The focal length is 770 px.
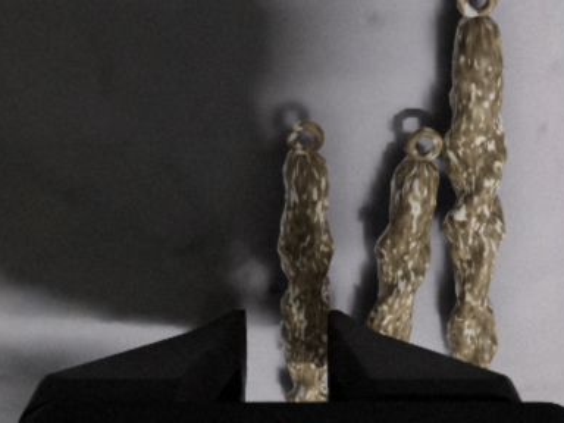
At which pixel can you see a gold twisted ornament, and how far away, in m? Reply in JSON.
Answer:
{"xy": [312, 265], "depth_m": 0.161}

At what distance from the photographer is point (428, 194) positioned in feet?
0.483

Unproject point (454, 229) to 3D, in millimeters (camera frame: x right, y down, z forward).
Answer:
(35, 4, 155)

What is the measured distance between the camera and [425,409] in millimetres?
95

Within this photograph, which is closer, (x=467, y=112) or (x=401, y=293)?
(x=467, y=112)

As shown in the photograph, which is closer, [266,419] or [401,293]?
[266,419]

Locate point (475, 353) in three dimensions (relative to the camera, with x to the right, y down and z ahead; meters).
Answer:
(0.044, 0.032, 0.176)

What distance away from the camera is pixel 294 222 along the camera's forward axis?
0.495 ft

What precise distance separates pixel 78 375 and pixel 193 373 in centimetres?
1.6

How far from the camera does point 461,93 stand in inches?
5.38

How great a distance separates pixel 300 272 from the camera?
16.2 cm

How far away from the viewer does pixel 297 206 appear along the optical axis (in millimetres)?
149

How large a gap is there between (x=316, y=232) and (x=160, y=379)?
0.061m

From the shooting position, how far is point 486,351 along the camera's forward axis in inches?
6.86

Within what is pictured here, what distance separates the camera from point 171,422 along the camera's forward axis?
9.4 cm

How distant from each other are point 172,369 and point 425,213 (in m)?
0.064

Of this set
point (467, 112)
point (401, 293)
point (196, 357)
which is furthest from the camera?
point (401, 293)

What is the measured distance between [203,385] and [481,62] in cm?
7.0
